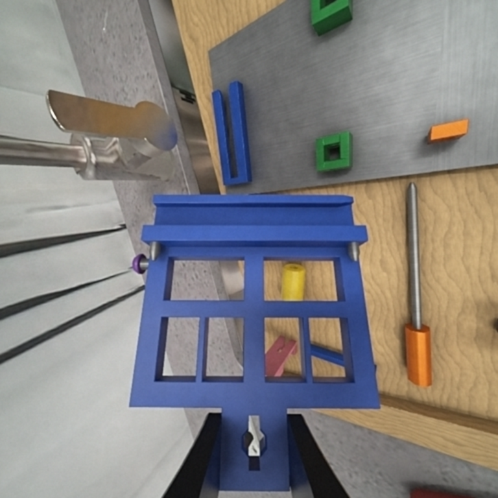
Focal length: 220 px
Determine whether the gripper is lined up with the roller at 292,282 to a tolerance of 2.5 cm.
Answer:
No.
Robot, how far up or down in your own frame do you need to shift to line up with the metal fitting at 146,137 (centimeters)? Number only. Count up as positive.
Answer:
+16.4
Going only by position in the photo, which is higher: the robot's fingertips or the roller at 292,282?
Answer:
The roller at 292,282.
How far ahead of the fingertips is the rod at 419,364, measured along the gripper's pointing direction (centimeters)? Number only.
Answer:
7.8
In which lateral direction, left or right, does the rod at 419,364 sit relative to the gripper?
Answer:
right
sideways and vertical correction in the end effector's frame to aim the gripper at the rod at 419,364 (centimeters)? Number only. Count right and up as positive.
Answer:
(+13.4, -2.2)
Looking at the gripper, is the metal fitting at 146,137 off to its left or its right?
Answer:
left
